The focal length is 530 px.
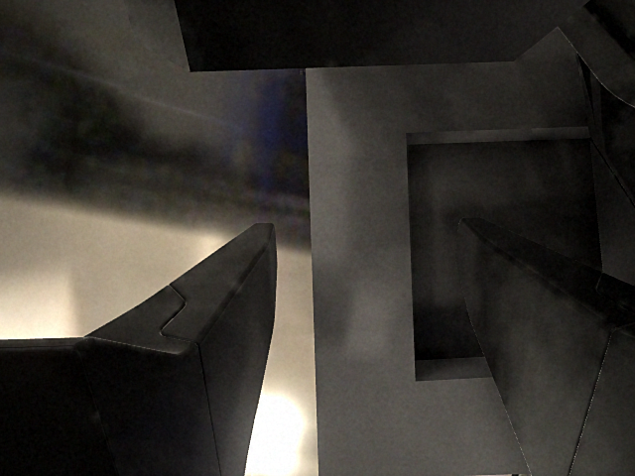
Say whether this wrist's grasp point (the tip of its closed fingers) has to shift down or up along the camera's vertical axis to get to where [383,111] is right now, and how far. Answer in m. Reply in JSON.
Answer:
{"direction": "up", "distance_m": 0.027}

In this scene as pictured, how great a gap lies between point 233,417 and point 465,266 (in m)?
0.054

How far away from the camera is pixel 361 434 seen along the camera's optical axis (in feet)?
0.353

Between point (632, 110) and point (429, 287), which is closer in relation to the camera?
point (632, 110)

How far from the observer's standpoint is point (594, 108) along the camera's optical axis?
0.316 feet

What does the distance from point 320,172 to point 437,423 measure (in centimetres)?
5.6

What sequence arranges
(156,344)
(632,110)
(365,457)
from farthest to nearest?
(365,457), (632,110), (156,344)

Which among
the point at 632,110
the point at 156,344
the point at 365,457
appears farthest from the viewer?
the point at 365,457

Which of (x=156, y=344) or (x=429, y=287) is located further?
(x=429, y=287)

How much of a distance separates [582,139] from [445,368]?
0.061 metres

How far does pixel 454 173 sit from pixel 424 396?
0.166ft

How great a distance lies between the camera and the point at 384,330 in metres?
0.107

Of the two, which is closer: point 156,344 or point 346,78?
point 156,344

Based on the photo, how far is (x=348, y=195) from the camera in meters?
0.106

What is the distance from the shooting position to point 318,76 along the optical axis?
0.106 metres

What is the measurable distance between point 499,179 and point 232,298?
0.075 m

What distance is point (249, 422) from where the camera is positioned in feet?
0.285

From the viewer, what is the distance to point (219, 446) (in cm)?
7.1

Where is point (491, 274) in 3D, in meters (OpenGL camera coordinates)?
(0.030, -0.006, -0.092)

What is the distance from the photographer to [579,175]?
4.76 inches

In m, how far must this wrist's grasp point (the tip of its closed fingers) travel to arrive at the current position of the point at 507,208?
0.036

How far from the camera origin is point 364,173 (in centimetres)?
10.6

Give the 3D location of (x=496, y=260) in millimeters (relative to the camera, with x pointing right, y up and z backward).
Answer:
(31, -4, -89)

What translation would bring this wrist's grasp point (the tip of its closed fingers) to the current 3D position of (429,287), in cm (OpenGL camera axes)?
(1.5, -1.0, -1.0)

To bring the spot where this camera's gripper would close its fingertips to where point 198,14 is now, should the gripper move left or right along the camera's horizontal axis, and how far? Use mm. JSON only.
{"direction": "left", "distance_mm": 19}

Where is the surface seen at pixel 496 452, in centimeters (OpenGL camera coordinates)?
(3.7, -4.4, -10.7)
